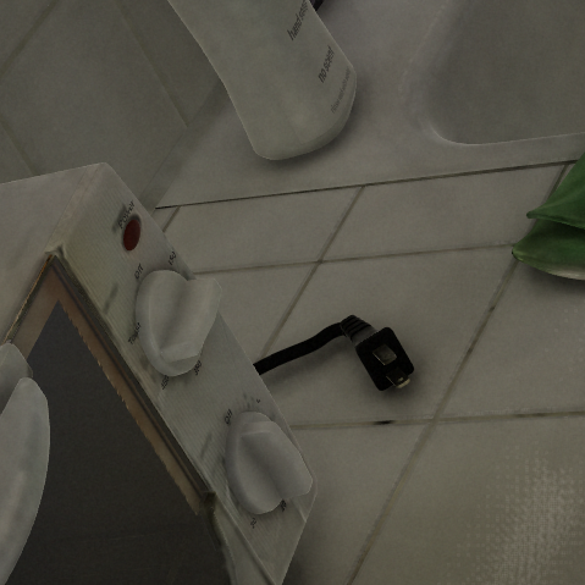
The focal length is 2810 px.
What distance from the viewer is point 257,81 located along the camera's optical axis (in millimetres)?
1366

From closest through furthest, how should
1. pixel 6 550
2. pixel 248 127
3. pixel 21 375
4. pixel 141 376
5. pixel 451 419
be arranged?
pixel 6 550, pixel 21 375, pixel 141 376, pixel 451 419, pixel 248 127

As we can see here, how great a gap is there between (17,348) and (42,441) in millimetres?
52

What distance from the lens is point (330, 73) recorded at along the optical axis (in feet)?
4.55

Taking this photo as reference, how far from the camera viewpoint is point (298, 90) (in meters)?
1.37

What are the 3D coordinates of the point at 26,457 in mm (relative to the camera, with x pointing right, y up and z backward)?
(-86, -53, -910)

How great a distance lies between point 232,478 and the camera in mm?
1072

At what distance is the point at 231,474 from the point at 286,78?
340 mm

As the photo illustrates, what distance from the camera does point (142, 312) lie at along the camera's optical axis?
1034mm

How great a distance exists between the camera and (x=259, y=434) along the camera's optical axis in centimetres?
107.1

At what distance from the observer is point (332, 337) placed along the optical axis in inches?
48.93

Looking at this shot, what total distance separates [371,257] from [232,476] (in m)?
0.24

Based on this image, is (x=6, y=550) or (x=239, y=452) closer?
(x=6, y=550)

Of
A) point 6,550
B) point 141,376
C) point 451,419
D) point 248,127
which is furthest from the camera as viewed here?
point 248,127

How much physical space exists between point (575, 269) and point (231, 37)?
243mm

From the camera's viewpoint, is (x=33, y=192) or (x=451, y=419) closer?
(x=33, y=192)

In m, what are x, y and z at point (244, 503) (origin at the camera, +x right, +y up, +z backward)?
(-0.018, -0.081, -1.077)

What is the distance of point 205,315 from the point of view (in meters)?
1.04

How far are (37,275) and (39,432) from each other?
8.8 cm

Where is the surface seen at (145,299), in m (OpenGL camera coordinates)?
(-0.054, -0.003, -1.035)

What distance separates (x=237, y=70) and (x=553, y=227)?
0.686 ft

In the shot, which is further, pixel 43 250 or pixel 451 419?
pixel 451 419

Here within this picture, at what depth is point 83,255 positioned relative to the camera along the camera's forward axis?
1.01m
